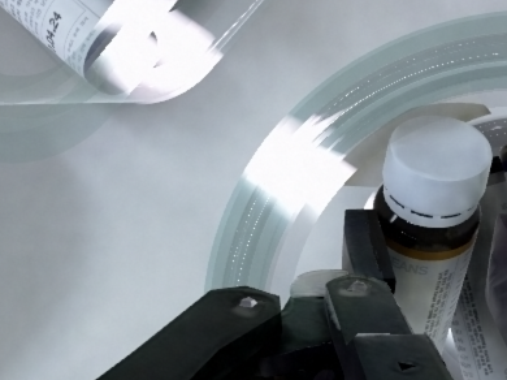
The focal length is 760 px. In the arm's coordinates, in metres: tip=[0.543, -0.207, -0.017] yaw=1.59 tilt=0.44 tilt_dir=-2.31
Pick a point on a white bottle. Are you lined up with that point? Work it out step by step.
White bottle: at (66, 3)
Spot straight below the gripper: (441, 242)
Error right in the picture ≈ -0.108 m
Error up in the picture ≈ 0.061 m
Picture right, in the arm's axes = (cos(yaw), sin(yaw)) = (cos(1.59), sin(1.59)) = (-0.019, 1.000)
Picture up, in the arm's axes = (-sin(yaw), cos(yaw)) = (-1.000, -0.019)
Move = error right × picture right + error up × picture up = -0.108 × (-0.019, 1.000) + 0.061 × (-1.000, -0.019) = (-0.059, -0.109) m
Goal = tip + move = (0.543, -0.207) + (-0.059, -0.109) = (0.484, -0.316) m
Distance to move = √((-0.059)² + (-0.109)²) = 0.124 m
Lined up (within 0.02 m)? 0.124 ≥ 0.02, so no
